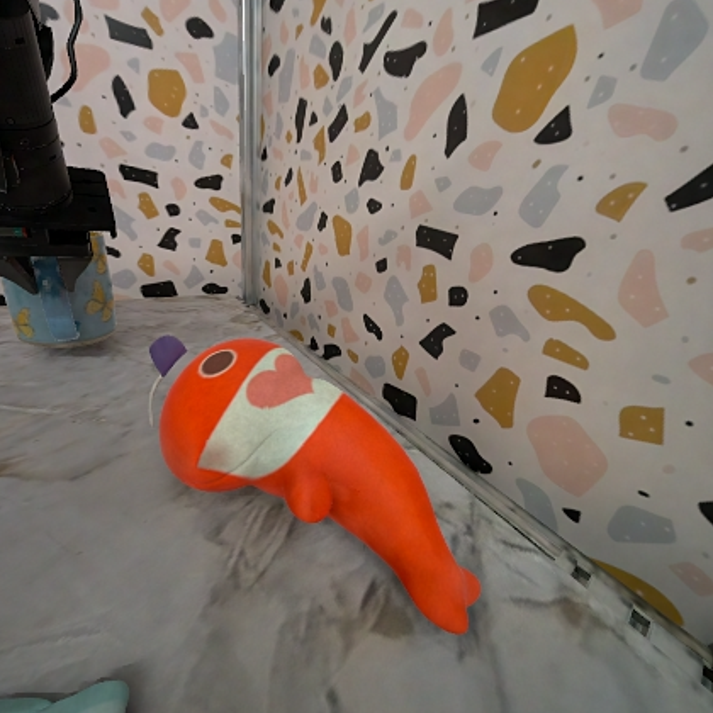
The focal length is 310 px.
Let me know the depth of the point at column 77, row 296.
30.3 cm from the camera.
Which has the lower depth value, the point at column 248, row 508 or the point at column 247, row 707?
Looks like the point at column 247, row 707.
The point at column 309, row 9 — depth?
Somewhere near 40.0 cm.
